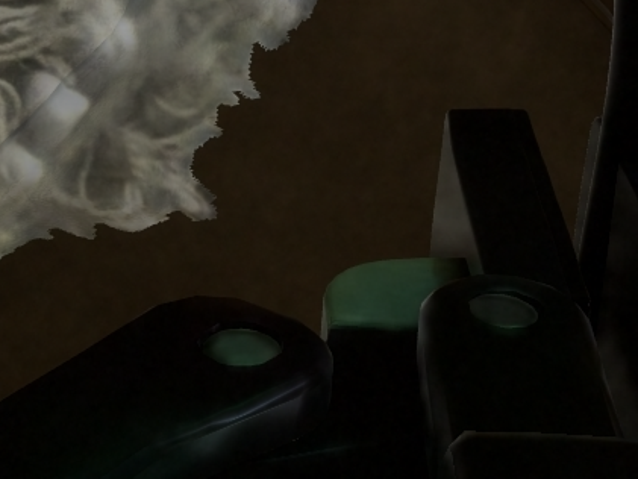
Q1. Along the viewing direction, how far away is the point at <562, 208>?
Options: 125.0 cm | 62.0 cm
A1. 62.0 cm

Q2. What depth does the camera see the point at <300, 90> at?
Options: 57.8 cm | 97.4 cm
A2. 57.8 cm

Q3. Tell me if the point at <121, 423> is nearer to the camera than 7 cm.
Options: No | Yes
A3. No

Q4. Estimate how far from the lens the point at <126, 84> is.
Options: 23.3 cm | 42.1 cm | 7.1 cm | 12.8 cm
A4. 42.1 cm

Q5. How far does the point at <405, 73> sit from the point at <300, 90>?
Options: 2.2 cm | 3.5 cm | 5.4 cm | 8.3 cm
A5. 3.5 cm

